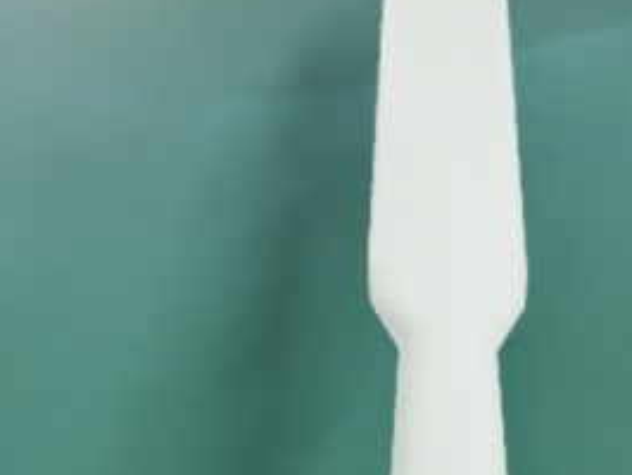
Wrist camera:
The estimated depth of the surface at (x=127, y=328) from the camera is 179 millimetres.
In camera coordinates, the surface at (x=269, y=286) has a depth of 184 millimetres.
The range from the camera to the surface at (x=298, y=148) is 210 millimetres.
